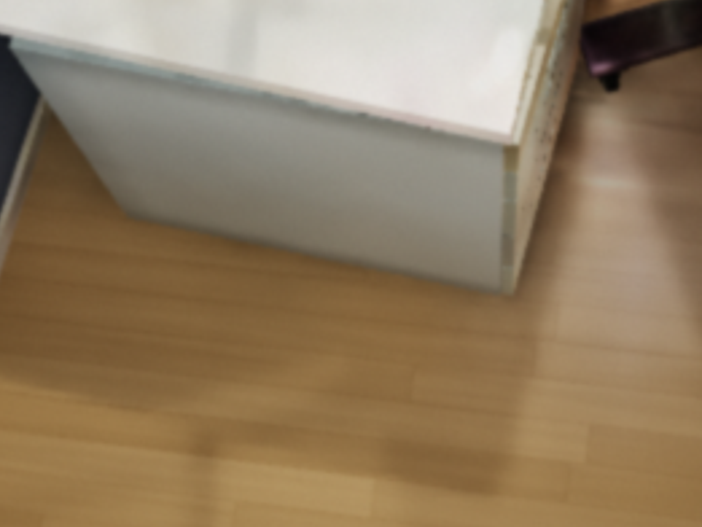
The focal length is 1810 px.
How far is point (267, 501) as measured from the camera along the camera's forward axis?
2.586 meters

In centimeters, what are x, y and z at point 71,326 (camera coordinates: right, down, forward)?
(-41.6, 9.4, 268.3)

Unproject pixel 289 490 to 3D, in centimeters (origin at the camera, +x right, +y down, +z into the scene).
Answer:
(-8.8, 32.3, 258.8)

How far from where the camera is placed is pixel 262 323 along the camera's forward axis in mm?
2659

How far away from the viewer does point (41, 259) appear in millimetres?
2717

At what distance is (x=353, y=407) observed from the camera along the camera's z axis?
2613 mm

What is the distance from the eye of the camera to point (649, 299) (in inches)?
103.14

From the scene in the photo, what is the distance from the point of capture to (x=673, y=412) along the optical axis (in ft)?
8.438

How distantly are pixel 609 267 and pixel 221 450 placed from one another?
24.44 inches

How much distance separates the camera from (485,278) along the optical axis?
8.391 ft

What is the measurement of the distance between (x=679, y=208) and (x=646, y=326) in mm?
186

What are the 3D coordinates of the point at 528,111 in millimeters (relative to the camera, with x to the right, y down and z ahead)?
(194, -166, 1972)

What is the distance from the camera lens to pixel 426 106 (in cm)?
194.4

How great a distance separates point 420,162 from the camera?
210.0cm
